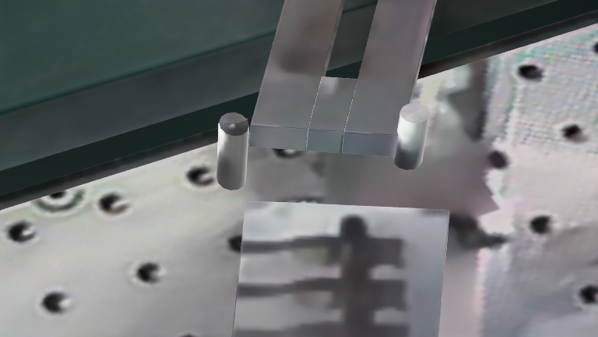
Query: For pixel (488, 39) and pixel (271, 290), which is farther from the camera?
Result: pixel (488, 39)
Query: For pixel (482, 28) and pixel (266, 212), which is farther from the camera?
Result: pixel (482, 28)
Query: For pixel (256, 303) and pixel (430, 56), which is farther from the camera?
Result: pixel (430, 56)
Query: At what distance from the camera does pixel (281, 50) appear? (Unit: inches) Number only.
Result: 19.0
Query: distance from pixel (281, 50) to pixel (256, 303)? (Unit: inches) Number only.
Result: 2.6
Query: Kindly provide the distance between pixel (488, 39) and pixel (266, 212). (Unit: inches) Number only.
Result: 5.7
